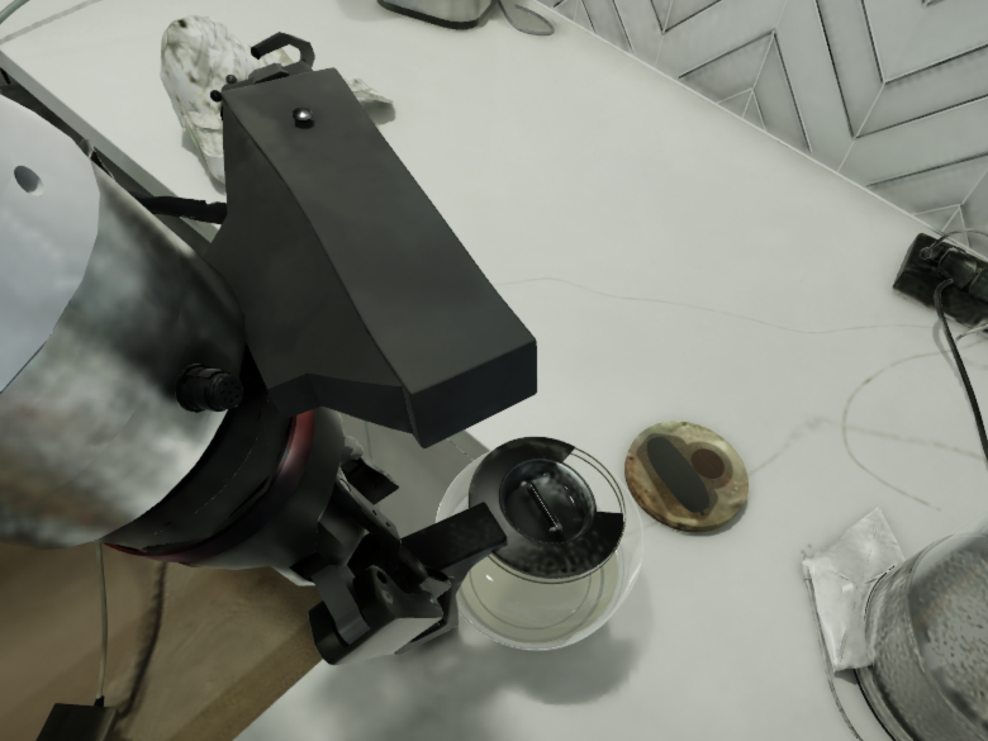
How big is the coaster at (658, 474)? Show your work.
True span ≈ 9.8 cm
Opposite edges: (629, 448), (743, 505)
Apparent span = √((743 − 629)² + (505 − 448)²) = 127 px
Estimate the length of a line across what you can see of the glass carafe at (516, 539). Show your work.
True span ≈ 12.3 cm
Opposite edges: (514, 439), (520, 649)
Apparent span = √((520 − 514)² + (649 − 439)²) = 210 px
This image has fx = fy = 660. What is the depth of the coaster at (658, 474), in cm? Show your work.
Distance = focal length × true span / apparent span = 660 × 9.8 / 127 = 50.9 cm
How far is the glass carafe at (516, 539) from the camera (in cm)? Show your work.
Distance = focal length × true span / apparent span = 660 × 12.3 / 210 = 38.7 cm
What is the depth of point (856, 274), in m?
0.733
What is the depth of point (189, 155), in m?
0.640
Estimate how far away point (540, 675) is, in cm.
41.4
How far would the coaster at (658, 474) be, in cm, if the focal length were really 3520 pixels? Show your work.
Distance = focal length × true span / apparent span = 3520 × 9.8 / 127 = 271.6 cm
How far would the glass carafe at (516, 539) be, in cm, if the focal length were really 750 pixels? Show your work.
Distance = focal length × true span / apparent span = 750 × 12.3 / 210 = 43.9 cm
